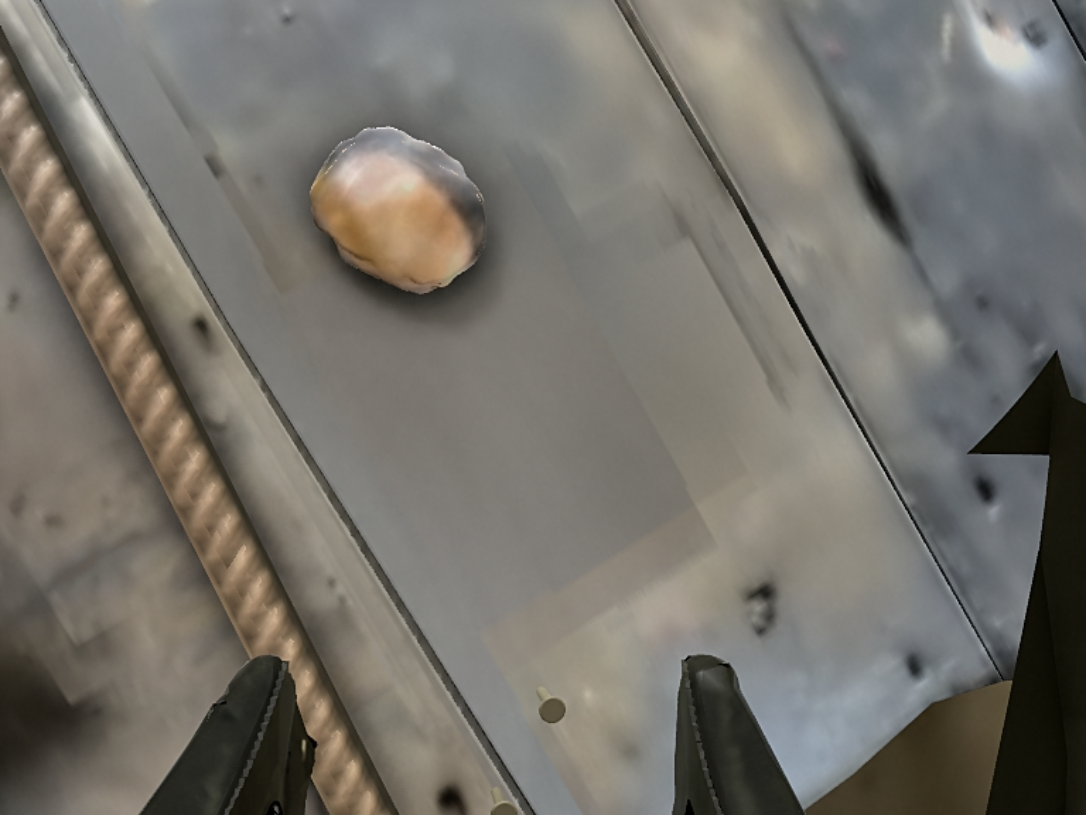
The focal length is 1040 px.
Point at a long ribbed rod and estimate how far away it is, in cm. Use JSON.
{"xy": [101, 297], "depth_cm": 22.6}
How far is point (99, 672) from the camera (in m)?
0.241
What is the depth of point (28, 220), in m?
0.228
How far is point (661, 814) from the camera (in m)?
0.266
